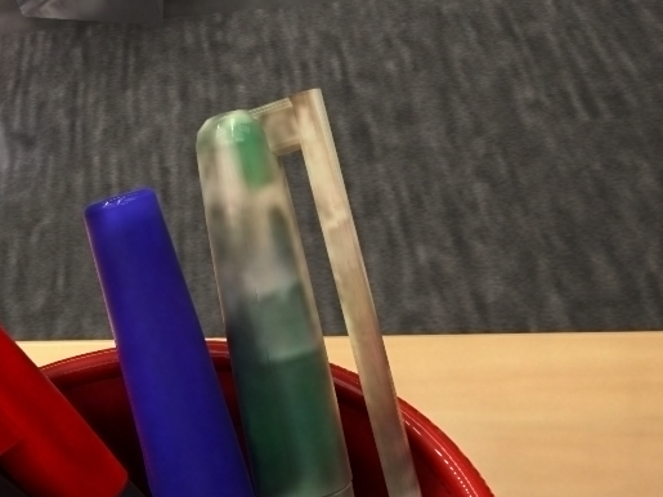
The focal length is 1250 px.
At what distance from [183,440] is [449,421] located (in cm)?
12.4

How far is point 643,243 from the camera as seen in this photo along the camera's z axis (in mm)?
1749

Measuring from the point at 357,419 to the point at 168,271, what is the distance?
0.03m

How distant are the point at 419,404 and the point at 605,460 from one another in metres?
0.04

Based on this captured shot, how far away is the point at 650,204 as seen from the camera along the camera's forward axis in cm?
180.8

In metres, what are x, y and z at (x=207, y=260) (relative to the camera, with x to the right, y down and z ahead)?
(-0.185, 0.018, 1.857)

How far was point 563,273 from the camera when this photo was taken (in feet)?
5.67

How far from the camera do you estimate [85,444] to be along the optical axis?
0.506 feet

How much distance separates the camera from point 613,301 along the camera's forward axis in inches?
65.95

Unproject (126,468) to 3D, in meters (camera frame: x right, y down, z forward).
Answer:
(-0.029, 0.031, 0.176)

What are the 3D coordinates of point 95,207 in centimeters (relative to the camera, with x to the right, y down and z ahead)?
(-2.7, -0.5, 14.1)

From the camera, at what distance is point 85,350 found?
289 mm

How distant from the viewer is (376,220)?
6.130 ft

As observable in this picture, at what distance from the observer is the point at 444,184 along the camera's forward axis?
1908mm

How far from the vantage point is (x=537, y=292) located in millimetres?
1708

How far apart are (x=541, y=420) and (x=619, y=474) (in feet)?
0.07

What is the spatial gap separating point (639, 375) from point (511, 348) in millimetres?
27

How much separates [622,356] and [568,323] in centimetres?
141.5
